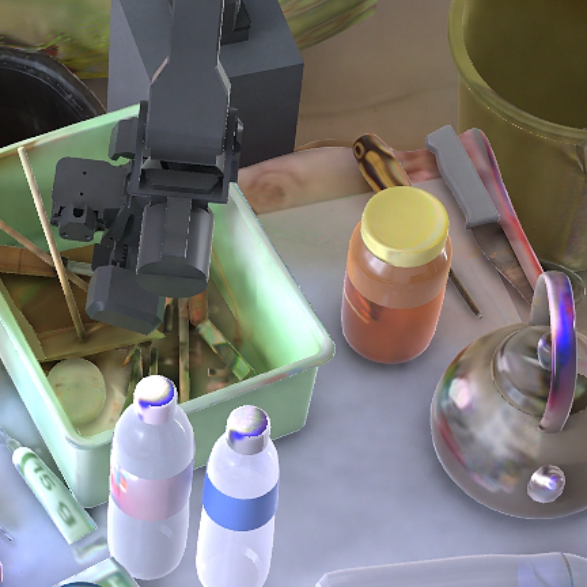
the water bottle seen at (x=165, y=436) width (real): 0.06 metres.
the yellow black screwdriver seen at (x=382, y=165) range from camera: 2.51 metres.
